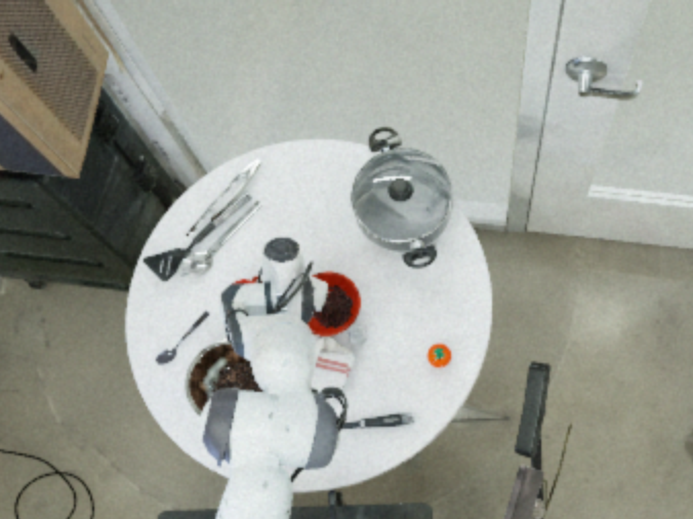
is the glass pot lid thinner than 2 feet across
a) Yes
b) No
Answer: a)
